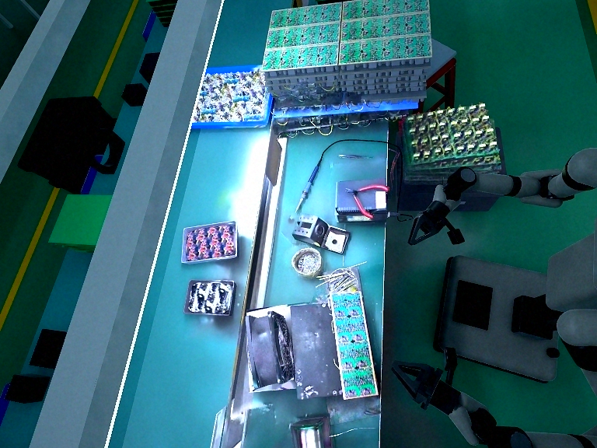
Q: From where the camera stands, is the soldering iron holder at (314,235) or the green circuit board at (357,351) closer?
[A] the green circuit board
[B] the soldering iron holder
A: A
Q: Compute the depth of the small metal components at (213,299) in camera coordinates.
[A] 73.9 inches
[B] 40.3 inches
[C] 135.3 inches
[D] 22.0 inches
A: B
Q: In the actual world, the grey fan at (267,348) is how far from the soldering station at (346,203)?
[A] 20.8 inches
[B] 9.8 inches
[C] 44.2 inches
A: A
